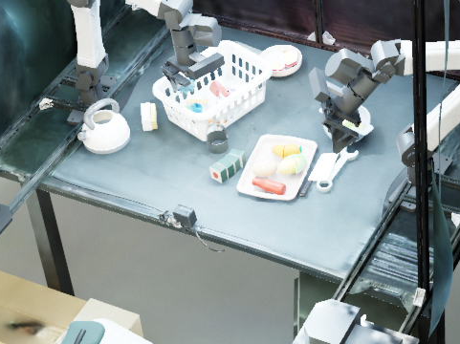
Q1. Is the white toy kettle small enough across to fit a 0.098 meters opening? Yes or no?
A1. No.

